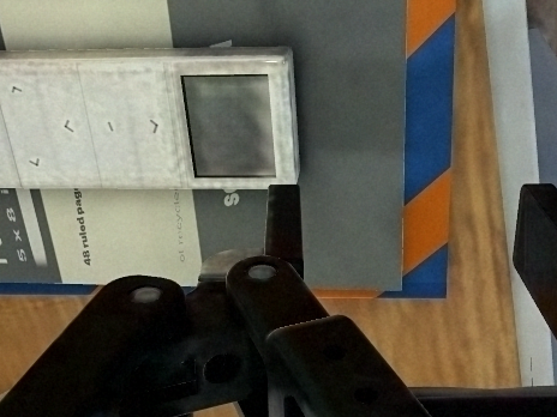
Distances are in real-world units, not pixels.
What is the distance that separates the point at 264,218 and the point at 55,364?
15.9cm

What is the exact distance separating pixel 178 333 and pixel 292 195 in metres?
0.050

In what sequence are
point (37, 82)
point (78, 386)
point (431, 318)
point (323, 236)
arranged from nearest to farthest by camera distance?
1. point (78, 386)
2. point (37, 82)
3. point (323, 236)
4. point (431, 318)

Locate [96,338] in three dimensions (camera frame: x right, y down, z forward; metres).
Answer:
(-0.026, 0.018, 0.106)

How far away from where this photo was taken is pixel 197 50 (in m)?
0.223

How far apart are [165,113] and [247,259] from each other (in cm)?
11.2

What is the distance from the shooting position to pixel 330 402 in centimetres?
8.6

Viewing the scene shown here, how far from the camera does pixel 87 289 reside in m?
0.291

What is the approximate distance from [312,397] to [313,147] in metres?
0.158

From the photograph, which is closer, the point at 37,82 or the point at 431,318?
the point at 37,82

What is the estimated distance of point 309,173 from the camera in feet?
0.805

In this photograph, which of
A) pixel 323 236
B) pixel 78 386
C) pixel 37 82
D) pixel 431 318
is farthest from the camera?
pixel 431 318

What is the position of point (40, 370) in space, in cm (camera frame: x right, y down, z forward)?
(-3.1, 2.1, 10.0)

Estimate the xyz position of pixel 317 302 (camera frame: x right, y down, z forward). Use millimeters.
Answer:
(6, 14, 113)

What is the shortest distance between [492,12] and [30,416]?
215 mm

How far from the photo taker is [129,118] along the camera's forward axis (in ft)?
0.751

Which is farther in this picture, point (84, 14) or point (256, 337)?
point (84, 14)

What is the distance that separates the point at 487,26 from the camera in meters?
0.256

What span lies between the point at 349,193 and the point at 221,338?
13.6cm

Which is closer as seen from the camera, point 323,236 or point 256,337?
point 256,337

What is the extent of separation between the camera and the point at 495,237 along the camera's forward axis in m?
0.287

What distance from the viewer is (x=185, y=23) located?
0.225m

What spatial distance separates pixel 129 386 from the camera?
119 millimetres
